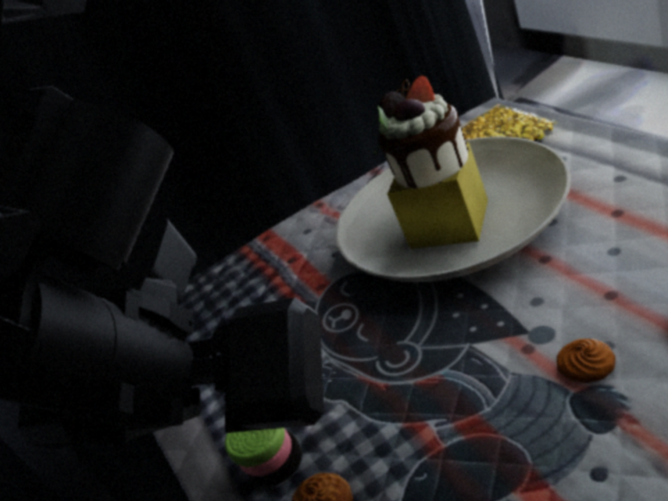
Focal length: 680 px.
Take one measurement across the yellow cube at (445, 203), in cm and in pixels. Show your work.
Actual span: about 8.1 cm
Endpoints: (398, 223), (484, 187)
Span in pixels = sqrt((484 - 398)^2 + (223 - 187)^2) = 93 px
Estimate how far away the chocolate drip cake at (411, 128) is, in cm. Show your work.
Actual span: about 8.3 cm
Endpoints: (383, 95), (452, 176)
Span in pixels = sqrt((452 - 383)^2 + (176 - 95)^2) = 106 px
Depth = focal length * actual span / span in pixels = 680 * 8.3 / 106 = 53.2 cm
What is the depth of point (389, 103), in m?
0.535
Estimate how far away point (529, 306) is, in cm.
48.2
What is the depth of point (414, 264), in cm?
56.4
